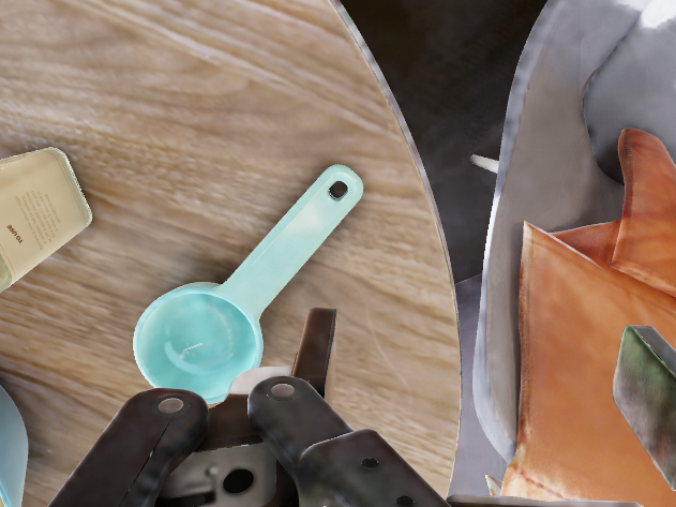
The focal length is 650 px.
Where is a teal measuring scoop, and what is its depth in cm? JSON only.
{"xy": [222, 340], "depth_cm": 35.4}
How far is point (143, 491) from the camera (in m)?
0.091
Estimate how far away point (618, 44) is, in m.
0.916
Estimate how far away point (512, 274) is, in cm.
79.8
